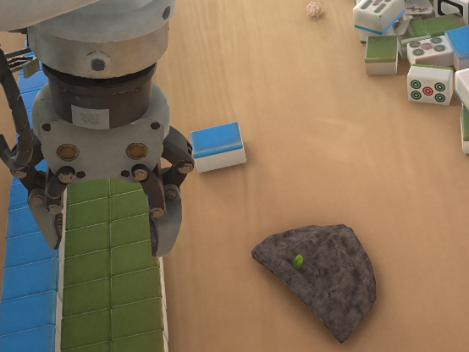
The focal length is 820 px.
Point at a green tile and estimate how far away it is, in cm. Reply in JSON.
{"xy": [102, 319], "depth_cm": 58.3}
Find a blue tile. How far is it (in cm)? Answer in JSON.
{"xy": [46, 301], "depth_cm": 59.9}
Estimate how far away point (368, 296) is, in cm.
57.1
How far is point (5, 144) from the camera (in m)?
0.428
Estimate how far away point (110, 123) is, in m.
0.451
